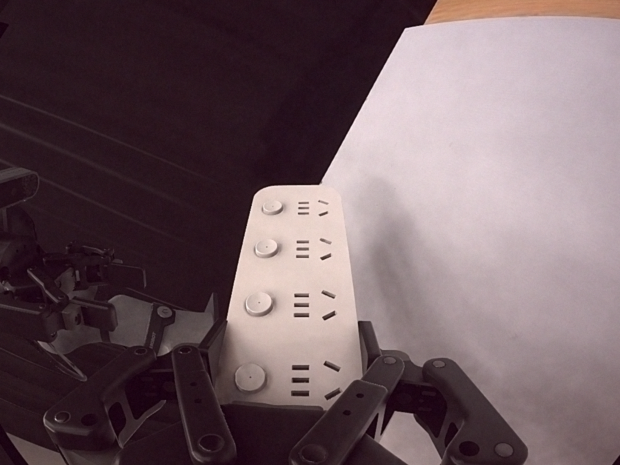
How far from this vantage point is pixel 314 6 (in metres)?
1.024

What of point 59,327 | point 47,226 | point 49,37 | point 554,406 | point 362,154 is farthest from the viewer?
point 47,226

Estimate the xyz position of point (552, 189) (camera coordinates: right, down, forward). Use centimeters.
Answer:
(14.2, -2.5, 14.0)

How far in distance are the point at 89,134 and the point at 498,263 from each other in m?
1.536

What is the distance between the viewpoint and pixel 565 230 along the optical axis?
4.99 inches

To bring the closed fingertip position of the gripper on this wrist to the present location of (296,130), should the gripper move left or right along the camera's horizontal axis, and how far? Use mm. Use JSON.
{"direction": "left", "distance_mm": 51}

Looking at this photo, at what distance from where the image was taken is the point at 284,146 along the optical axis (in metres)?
1.313

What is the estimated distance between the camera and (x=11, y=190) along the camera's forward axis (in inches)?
7.30

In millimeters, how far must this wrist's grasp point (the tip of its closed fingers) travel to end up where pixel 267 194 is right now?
112

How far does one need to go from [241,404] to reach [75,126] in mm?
1534

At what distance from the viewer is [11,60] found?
76.4 cm

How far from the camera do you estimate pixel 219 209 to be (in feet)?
4.450

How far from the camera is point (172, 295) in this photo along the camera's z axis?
1.569m

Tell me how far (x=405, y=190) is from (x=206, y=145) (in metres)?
1.149

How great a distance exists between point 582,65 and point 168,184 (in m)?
1.394

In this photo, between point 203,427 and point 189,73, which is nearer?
point 203,427

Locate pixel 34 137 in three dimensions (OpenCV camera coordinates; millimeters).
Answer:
(-1316, -452, 1000)

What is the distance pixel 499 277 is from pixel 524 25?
0.213 m

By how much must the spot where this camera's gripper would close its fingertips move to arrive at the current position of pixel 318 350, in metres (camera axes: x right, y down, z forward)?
(0.012, 0.001, -0.026)

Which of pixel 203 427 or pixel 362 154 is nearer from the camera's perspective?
pixel 203 427

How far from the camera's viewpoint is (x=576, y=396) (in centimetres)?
9.3

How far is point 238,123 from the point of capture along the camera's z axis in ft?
4.038

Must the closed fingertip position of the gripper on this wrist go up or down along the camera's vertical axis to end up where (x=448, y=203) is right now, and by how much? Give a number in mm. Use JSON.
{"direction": "up", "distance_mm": 76}

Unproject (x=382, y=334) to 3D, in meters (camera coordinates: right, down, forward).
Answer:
(0.057, 0.079, 0.226)

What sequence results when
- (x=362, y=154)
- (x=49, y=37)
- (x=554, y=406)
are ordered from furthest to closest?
(x=49, y=37), (x=362, y=154), (x=554, y=406)

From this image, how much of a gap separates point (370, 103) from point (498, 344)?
1.040ft

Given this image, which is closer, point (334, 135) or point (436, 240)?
point (436, 240)
